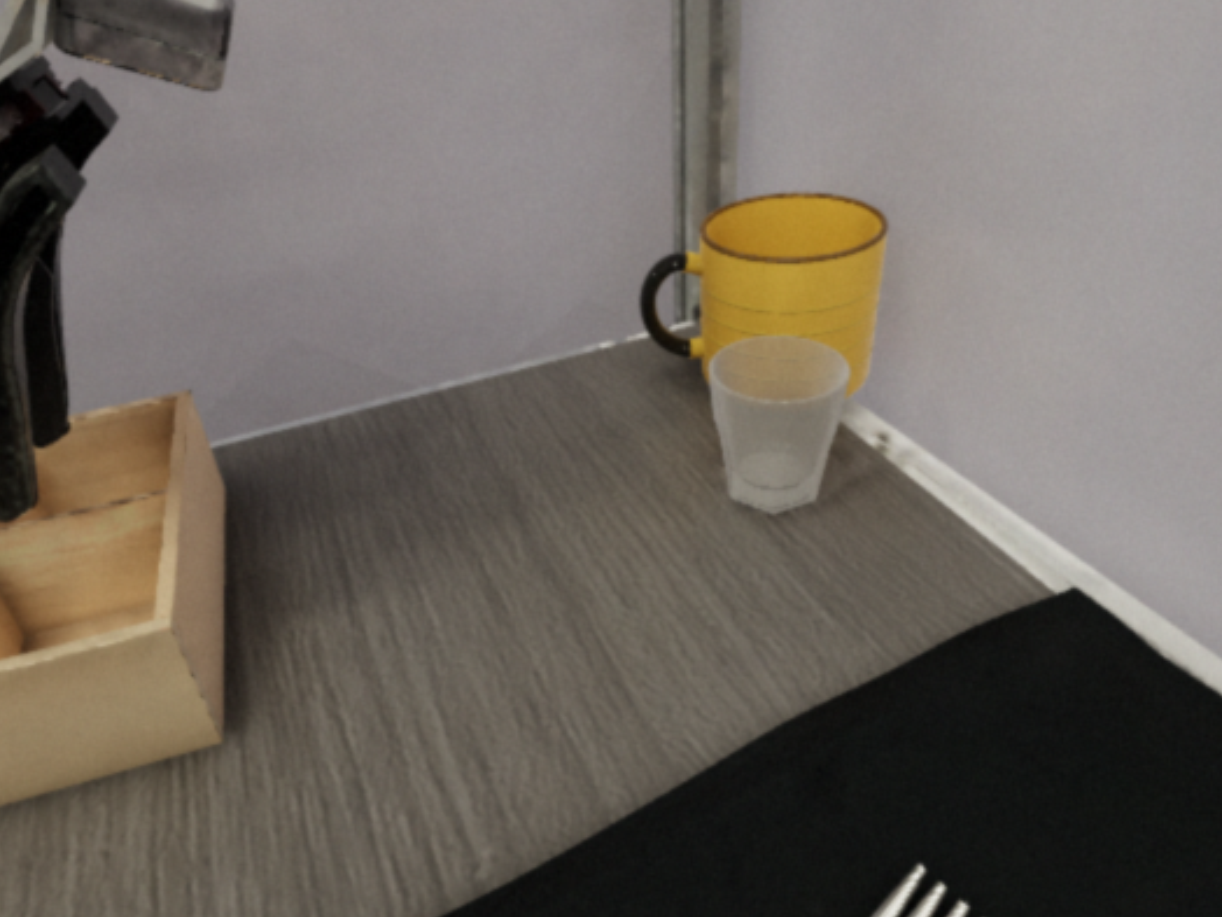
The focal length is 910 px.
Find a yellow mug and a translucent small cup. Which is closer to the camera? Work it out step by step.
Yellow mug: pixel (782, 274), depth ≈ 40.7 cm
Translucent small cup: pixel (777, 442), depth ≈ 36.0 cm
Compare the depths: 36.0 < 40.7
Answer: translucent small cup
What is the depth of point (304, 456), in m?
0.463
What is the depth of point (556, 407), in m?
0.480
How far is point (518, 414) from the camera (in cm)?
47.8
